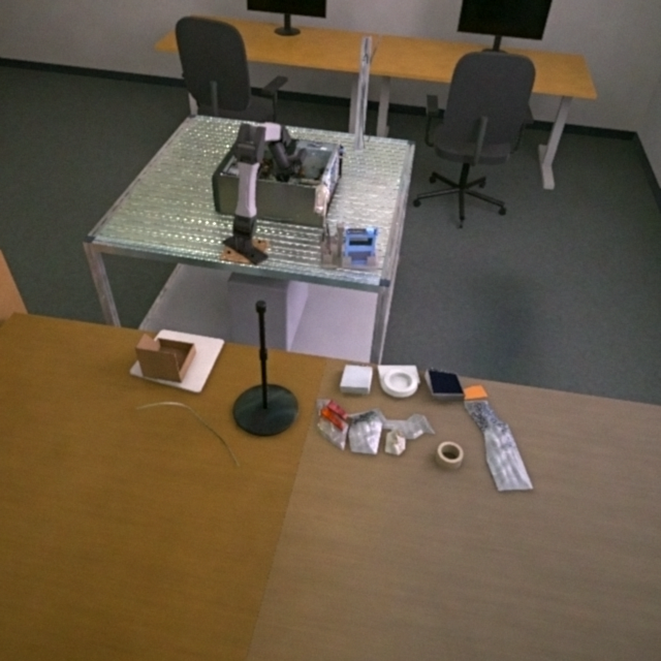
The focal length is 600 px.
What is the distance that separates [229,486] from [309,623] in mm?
426

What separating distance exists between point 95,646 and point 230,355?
0.940 metres

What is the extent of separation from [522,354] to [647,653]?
1.901 meters

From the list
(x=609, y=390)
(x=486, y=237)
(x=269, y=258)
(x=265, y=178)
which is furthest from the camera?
(x=486, y=237)

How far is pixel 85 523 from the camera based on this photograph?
1.571 meters

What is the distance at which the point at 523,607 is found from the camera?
1.458 m

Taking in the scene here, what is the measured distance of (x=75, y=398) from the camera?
187.2cm

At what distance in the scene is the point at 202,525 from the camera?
1.580 m

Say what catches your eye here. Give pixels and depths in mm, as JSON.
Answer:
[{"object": "open cardboard box", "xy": [166, 364], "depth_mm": 1871}, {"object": "tape roll", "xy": [455, 449], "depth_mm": 1756}, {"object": "stand", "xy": [278, 408], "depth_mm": 1848}, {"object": "flat white rectangle", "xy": [195, 378], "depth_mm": 1938}, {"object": "hard drive", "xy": [357, 243], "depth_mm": 2224}]

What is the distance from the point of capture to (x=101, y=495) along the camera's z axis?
1632 mm

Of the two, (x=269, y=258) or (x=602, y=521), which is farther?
(x=269, y=258)

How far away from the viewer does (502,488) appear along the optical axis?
169.0 centimetres

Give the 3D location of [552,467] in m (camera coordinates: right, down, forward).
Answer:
(0.647, 0.399, 1.757)

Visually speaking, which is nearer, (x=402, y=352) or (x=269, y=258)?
(x=269, y=258)

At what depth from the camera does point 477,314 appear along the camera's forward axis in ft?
11.120

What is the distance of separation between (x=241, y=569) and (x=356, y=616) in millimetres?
305

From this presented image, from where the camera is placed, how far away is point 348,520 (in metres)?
1.608

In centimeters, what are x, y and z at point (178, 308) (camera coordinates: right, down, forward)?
(-78.5, -11.4, 310.1)
